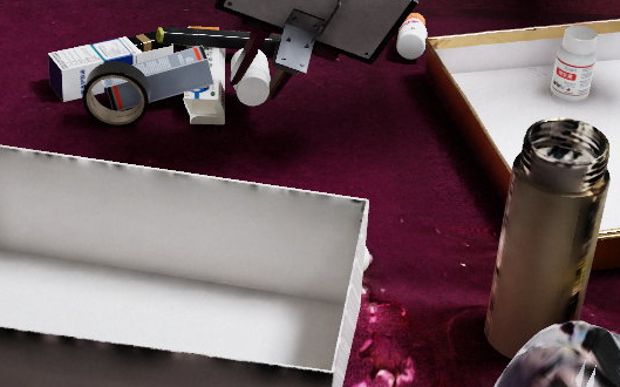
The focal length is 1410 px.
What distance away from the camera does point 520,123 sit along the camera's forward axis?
1.27 m

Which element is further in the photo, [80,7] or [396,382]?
[80,7]

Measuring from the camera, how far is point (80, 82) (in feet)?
4.12

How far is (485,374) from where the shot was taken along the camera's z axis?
1.00m

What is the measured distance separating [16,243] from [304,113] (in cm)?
31.6

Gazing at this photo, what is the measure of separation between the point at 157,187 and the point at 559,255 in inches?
11.40

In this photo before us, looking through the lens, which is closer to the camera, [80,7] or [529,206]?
[529,206]

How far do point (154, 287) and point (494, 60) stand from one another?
1.507 ft

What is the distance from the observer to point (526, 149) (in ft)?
3.06

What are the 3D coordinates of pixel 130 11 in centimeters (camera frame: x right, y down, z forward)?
(-17.9, -18.2, 140.5)

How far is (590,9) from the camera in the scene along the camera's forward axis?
1.47 metres

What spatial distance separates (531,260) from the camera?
959mm

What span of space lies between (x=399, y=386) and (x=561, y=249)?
5.84 inches

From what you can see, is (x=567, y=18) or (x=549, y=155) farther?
(x=567, y=18)

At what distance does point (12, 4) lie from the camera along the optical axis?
4.587 feet

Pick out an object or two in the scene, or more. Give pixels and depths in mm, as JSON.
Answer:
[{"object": "thermos flask", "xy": [533, 217], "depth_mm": 940}, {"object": "white pill bottle", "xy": [579, 74], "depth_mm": 1291}, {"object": "black tape roll", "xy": [128, 73], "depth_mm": 1204}]

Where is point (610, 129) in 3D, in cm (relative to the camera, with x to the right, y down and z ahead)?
(27.2, -5.8, 127.6)

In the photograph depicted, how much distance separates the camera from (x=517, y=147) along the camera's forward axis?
4.072ft
